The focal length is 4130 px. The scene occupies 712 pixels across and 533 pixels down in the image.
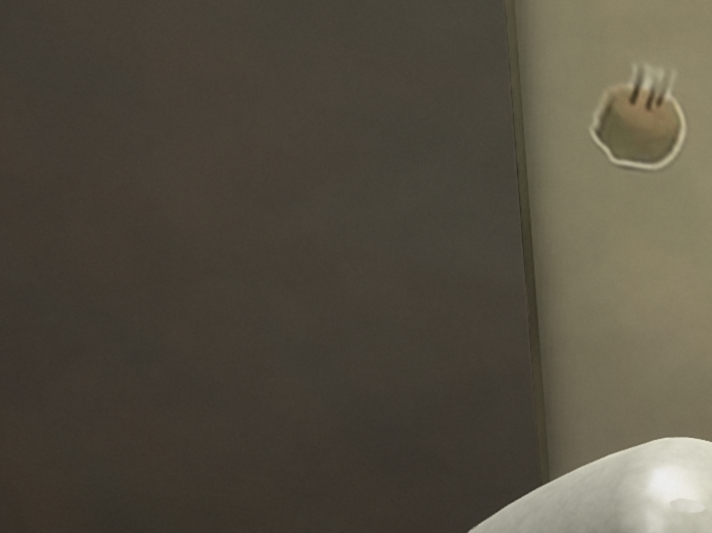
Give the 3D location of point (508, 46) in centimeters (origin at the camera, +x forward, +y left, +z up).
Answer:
(163.9, -6.0, 8.7)

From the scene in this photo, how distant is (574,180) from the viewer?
1684mm

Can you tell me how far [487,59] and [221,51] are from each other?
112mm

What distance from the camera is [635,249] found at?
1690 millimetres

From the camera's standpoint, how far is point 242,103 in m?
1.686

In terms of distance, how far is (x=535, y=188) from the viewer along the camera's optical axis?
1.692 meters

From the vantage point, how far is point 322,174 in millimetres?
1691

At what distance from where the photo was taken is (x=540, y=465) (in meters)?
1.731

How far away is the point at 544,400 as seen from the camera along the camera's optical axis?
5.710 feet

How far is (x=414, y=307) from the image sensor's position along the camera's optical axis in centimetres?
170.9

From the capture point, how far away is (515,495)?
5.707 ft

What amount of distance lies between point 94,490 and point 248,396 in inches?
3.67

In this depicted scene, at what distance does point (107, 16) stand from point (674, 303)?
26.0 cm

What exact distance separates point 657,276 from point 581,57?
10.1cm

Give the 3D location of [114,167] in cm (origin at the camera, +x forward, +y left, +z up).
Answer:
(171.9, 10.0, 4.1)

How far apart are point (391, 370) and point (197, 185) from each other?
112 millimetres

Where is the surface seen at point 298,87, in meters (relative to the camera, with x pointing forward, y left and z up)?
(1.675, 0.023, 0.073)

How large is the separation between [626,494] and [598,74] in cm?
25.7
